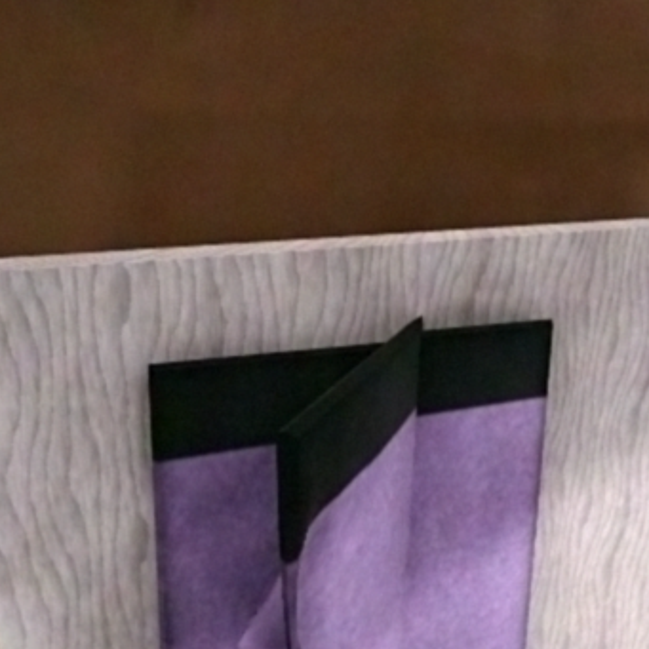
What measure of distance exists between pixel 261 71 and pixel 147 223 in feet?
0.24

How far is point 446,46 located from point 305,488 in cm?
21.6

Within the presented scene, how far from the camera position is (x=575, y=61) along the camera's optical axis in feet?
0.90

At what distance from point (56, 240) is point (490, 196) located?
19.2cm

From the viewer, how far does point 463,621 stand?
0.617 ft

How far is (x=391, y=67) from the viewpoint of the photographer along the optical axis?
0.773 feet

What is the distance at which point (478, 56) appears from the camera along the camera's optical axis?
25.1 centimetres

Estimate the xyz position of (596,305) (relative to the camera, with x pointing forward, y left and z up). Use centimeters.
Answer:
(19.0, -8.9, 0.6)

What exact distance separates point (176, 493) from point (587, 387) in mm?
142

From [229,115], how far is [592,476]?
0.627 ft

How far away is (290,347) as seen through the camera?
14.8cm

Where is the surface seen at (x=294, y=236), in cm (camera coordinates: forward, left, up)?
(23.6, 1.4, 3.7)

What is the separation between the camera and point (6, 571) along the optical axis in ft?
0.43

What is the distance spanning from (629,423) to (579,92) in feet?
0.54

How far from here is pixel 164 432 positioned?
0.439 feet

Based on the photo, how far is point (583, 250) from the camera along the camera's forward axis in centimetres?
18.2

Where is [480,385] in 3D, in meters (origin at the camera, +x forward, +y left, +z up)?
(0.166, -0.045, -0.018)

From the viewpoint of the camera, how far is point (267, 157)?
8.78 inches
